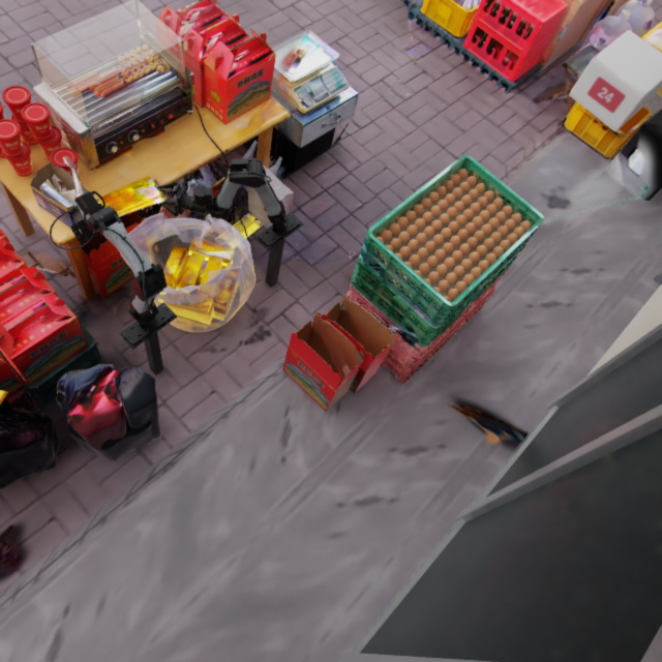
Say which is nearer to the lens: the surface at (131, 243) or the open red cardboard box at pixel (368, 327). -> The surface at (131, 243) sits closer.
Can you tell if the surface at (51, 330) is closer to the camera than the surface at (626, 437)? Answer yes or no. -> No.
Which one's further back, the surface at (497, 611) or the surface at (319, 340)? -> My answer is the surface at (319, 340).
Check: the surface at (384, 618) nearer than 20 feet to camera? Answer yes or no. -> Yes.
